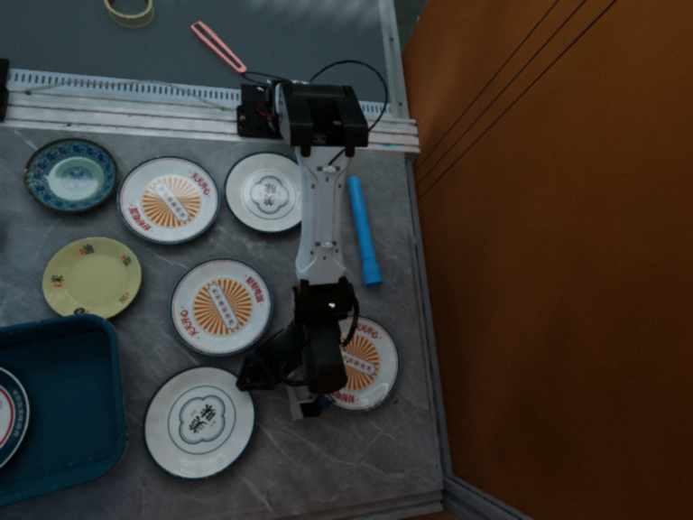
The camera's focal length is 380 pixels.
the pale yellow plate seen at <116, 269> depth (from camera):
0.681 meters
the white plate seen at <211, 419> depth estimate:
0.654 meters
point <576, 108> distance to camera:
0.475 meters
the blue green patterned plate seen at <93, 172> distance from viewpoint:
0.714 meters
